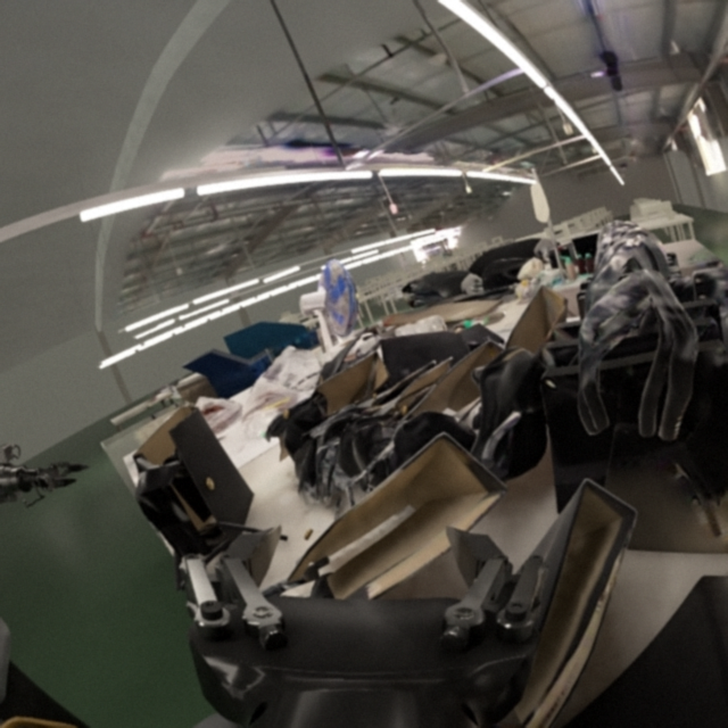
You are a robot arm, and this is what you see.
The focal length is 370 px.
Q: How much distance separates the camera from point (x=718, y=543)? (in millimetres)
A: Point (x=718, y=543) sits about 210 mm away.
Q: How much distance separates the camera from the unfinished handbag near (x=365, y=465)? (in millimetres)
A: The unfinished handbag near (x=365, y=465) sits about 522 mm away.
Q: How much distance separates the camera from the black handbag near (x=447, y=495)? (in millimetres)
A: The black handbag near (x=447, y=495) sits about 375 mm away.
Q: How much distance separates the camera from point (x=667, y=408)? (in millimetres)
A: Point (x=667, y=408) sits about 235 mm away.
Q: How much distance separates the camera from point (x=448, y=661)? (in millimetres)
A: Point (x=448, y=661) sits about 66 mm away.
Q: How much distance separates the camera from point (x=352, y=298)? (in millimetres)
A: Point (x=352, y=298) sits about 1757 mm away.
